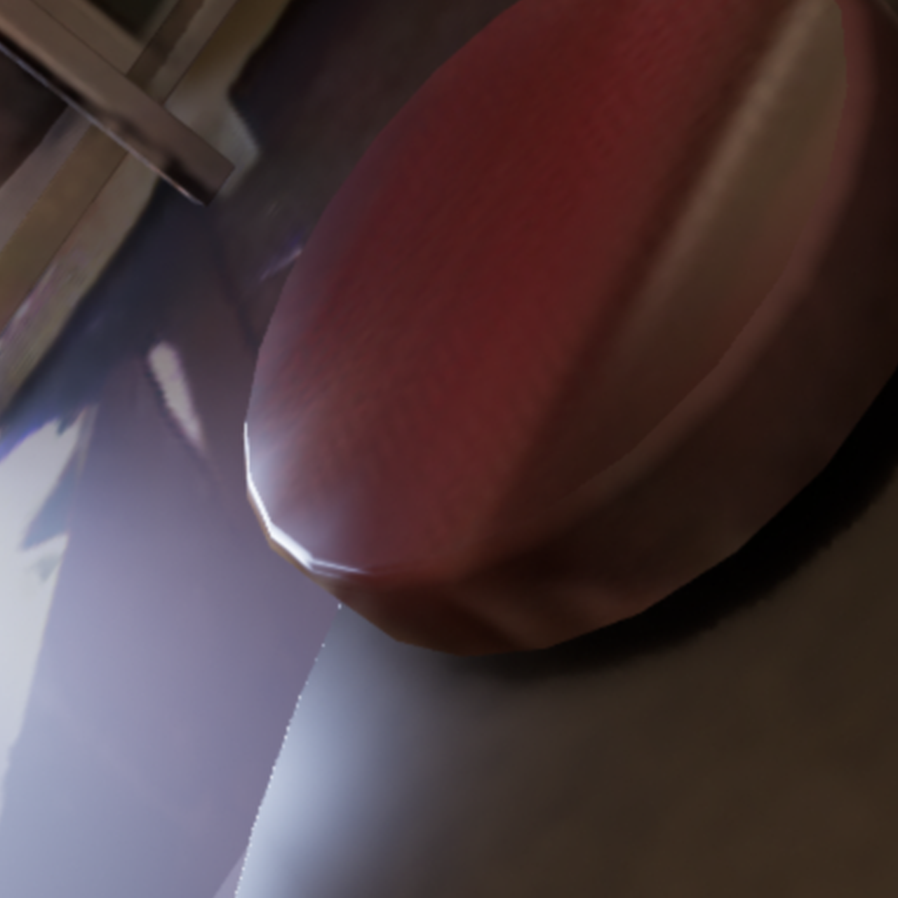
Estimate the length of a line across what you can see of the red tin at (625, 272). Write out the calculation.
Real span ~ 13.5 cm
Edges: (316, 582), (890, 8)
Span in pixels = sqrt((890 - 316)**2 + (582 - 8)**2) = 812 px
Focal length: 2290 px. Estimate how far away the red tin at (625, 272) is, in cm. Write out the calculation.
Distance from the camera = focal length * real span / span in pixels = 2290 * 13.5 / 812 = 38.1 cm
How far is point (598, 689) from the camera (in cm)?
38.3
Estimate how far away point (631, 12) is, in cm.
41.6
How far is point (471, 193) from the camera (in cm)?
42.3
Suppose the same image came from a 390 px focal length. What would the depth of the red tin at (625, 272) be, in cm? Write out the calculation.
Distance from the camera = focal length * real span / span in pixels = 390 * 13.5 / 812 = 6.5 cm
